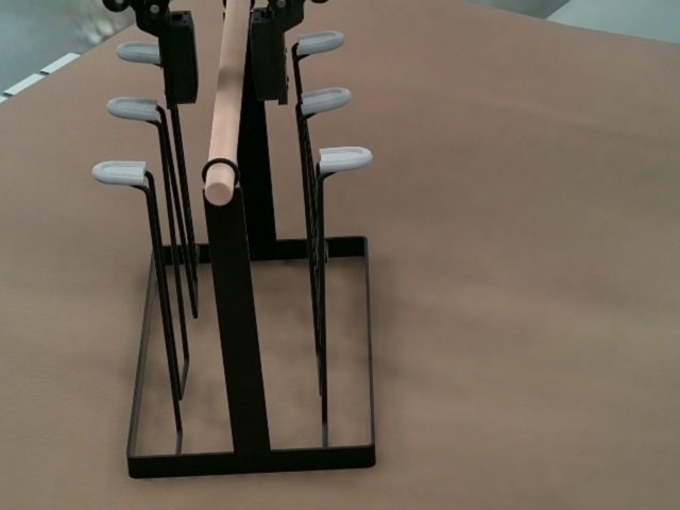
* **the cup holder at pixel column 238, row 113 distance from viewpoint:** 1.2 m.
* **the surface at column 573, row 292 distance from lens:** 1.4 m.
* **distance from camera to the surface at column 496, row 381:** 1.3 m.
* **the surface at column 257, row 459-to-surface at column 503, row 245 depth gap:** 0.2 m.
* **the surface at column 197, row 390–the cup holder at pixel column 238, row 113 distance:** 0.2 m.
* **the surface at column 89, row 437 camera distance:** 1.3 m.
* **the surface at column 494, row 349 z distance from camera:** 1.3 m.
